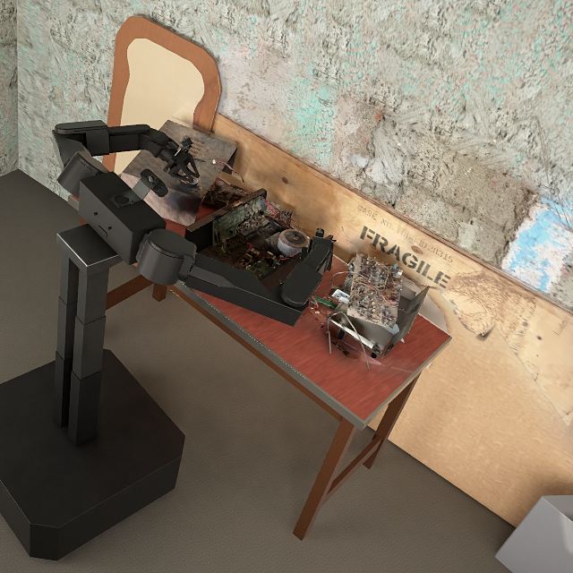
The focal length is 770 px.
Depth estimate for the point at (x=279, y=543), please. (Unit: m) Return JSON.
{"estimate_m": 2.79}

distance from camera to the point at (x=387, y=271)? (Unit: m) Return JSON.
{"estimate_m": 2.67}

Which has more distance from the camera: the large beige circuit board @ (x=380, y=279) or the point at (x=429, y=409)? Return JSON.
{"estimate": "point at (x=429, y=409)"}

Depth estimate for the point at (x=125, y=35), please. (Unit: m) Return JSON.
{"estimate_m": 3.11}

Please tell me the depth of the point at (x=4, y=537) as seen from the camera. (Unit: m) Return JSON.
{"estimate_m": 2.59}

how far between the point at (x=279, y=543) and the point at (x=93, y=269)
(Unit: m) Return JSON.
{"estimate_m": 1.30}

Could you estimate how much farther the point at (x=547, y=407) is from the camera than the point at (x=93, y=269)? (Unit: m) Return JSON.
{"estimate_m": 0.67}

